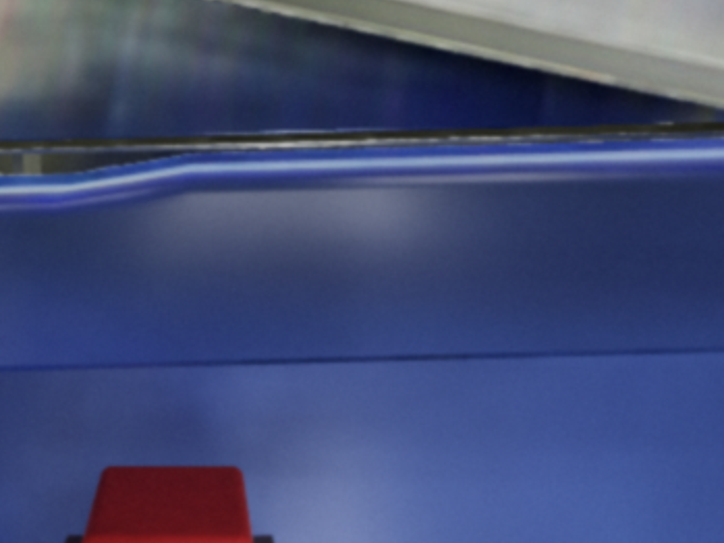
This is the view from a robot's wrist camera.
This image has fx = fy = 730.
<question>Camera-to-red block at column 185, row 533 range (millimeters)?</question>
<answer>157 mm</answer>
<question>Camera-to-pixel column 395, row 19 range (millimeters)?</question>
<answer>209 mm</answer>
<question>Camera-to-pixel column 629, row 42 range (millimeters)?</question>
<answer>239 mm</answer>
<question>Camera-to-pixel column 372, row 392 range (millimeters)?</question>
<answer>265 mm</answer>
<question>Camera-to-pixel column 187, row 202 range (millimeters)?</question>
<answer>77 mm</answer>
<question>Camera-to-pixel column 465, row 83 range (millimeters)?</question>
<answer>236 mm</answer>
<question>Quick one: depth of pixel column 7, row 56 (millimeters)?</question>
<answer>200 mm</answer>
